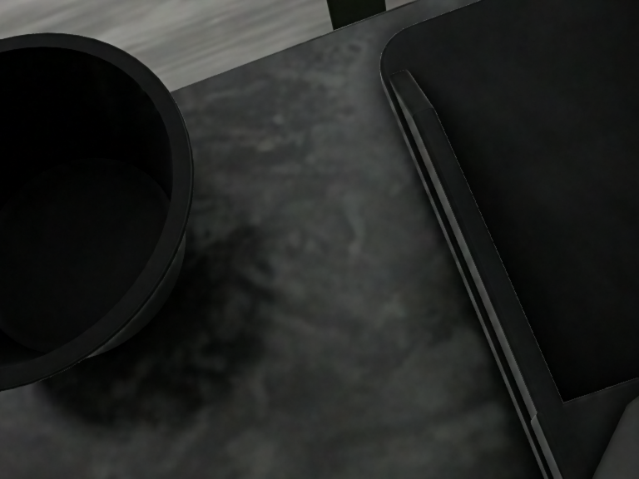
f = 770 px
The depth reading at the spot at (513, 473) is 36.5 cm.
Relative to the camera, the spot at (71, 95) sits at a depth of 41.0 cm.
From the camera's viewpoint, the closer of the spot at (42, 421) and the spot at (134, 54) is the spot at (42, 421).
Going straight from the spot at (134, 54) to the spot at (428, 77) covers 126.3 cm.
